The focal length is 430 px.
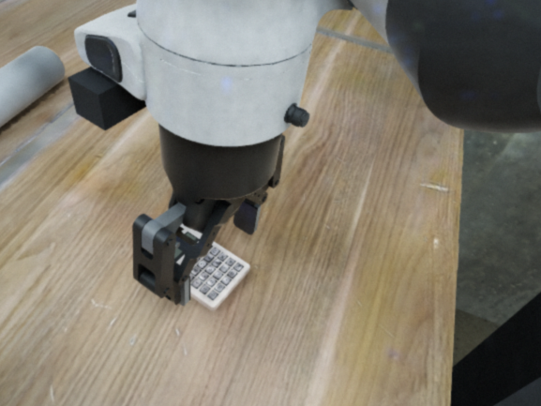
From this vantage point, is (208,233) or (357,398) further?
(357,398)

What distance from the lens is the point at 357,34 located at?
0.761 m

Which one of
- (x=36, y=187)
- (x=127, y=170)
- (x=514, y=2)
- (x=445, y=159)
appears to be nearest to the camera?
(x=514, y=2)

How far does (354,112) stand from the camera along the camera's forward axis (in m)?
0.593

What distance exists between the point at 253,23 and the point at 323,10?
4.7 cm

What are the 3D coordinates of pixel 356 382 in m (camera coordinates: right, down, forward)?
(0.068, 0.141, 0.337)

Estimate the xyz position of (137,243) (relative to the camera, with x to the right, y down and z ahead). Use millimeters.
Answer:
(-82, 25, 261)

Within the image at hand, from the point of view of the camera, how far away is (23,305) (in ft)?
1.114

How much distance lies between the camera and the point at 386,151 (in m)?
0.544

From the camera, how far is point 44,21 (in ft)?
2.112

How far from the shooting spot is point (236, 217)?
1.264 feet

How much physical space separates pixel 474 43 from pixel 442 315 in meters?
0.320

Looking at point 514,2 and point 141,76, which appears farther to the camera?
point 141,76

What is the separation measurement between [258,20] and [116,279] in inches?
10.62

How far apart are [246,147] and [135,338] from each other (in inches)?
7.71

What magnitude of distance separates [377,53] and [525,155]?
0.535m

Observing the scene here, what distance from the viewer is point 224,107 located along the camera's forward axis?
201 millimetres

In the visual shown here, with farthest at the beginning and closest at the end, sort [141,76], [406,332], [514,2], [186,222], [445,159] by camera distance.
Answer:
[445,159] → [406,332] → [186,222] → [141,76] → [514,2]

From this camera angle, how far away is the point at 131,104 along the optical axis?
0.863 ft

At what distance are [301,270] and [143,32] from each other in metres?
0.265

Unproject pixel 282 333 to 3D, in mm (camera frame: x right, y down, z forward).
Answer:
(10, 109, 356)

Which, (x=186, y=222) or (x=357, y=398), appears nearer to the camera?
(x=186, y=222)

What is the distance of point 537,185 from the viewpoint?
106.1cm
